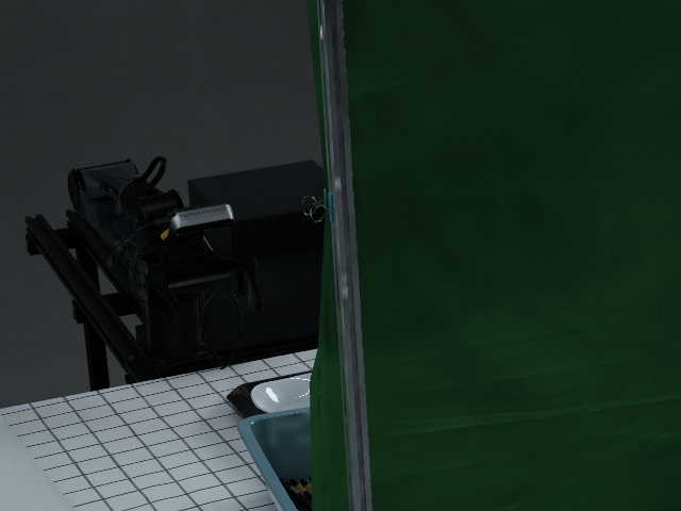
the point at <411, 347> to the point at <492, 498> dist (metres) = 0.21
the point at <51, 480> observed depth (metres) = 2.68
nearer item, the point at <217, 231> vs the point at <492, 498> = point at <492, 498>
